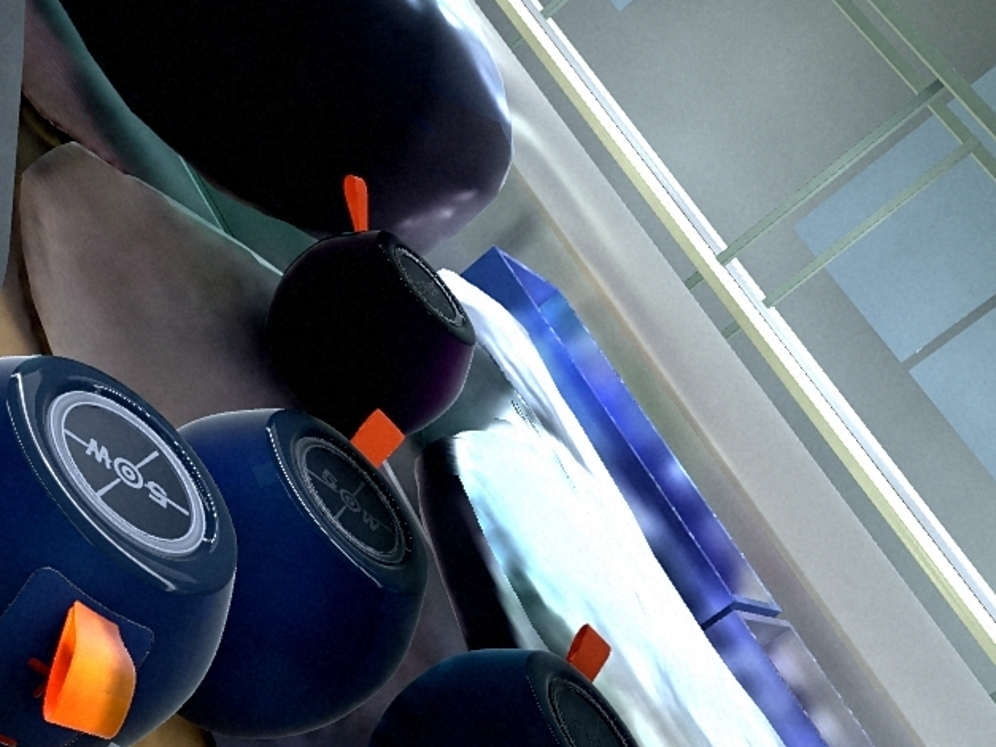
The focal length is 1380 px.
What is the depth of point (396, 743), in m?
0.57
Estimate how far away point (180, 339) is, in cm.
75.8
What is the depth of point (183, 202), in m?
0.90
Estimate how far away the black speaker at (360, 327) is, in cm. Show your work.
True span ≈ 12.9 cm
Endpoints: (301, 254), (435, 420)
Apparent span = √((435 − 301)² + (420 − 254)²) = 213 px
Distance from the camera = focal length × true span ÷ apparent span = 1380 × 12.9 ÷ 213 = 83.6 cm
